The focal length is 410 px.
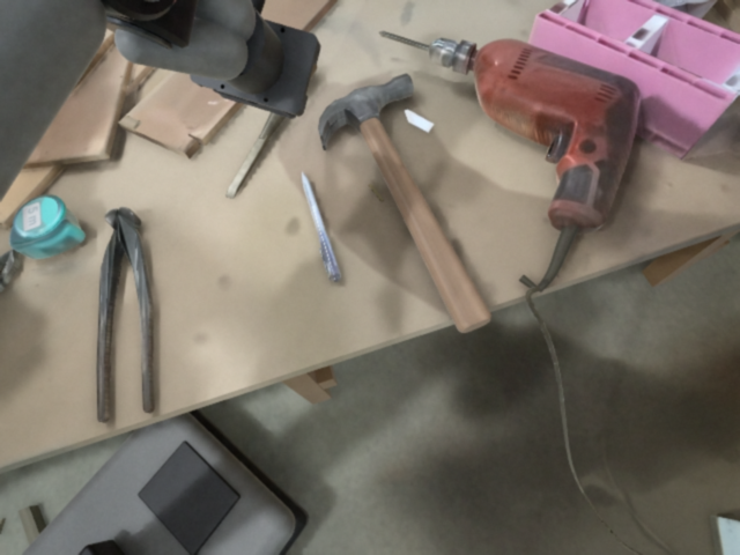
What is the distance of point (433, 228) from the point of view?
40.8 centimetres

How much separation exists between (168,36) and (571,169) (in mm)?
353

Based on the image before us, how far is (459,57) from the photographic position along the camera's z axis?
0.47m

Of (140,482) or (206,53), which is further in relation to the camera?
(140,482)

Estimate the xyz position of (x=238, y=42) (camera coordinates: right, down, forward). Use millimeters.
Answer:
(-92, -166, 287)

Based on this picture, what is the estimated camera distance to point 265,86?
1.115ft

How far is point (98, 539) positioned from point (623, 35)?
52.94 inches

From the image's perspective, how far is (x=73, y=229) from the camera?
44.4 centimetres

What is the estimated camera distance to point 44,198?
17.64 inches

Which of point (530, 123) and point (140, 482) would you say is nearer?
point (530, 123)

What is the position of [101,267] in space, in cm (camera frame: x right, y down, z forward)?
(-28.6, -1.0, 43.4)

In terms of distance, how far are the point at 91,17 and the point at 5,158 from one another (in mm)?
74

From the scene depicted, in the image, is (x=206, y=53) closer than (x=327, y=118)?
Yes

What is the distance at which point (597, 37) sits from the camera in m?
0.44

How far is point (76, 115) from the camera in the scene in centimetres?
53.1

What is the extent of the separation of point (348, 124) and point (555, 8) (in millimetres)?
272

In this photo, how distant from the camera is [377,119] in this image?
48.1 centimetres
